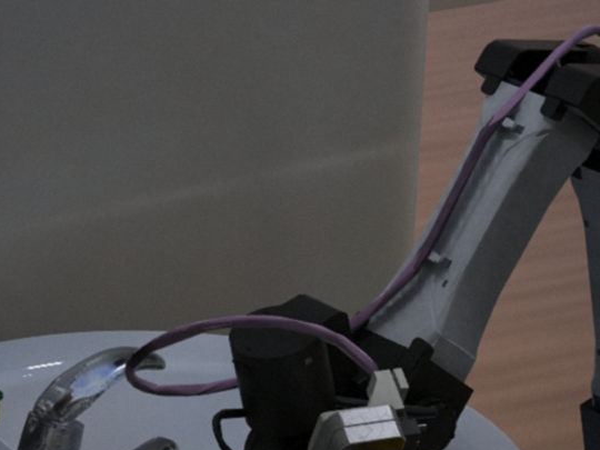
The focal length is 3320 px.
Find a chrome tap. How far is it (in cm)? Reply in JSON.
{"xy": [87, 373], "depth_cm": 252.9}
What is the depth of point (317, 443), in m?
1.932
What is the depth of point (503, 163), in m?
2.064
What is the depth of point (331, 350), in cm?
200.3
